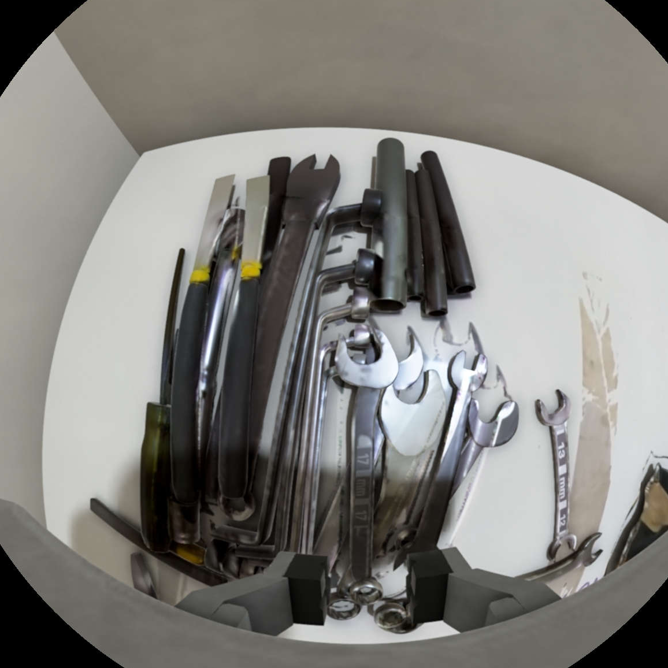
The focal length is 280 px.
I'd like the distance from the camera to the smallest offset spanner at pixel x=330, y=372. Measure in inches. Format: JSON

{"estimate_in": 7.0}

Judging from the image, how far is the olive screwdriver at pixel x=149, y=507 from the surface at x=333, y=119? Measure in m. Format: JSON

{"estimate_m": 0.401}

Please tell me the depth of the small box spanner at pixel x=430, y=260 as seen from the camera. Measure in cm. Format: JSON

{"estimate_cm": 18.5}

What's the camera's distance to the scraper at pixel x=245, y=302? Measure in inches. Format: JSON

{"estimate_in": 7.0}

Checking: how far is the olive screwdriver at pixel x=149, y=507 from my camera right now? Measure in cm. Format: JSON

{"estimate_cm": 14.6}

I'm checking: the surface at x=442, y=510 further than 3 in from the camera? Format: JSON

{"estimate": true}

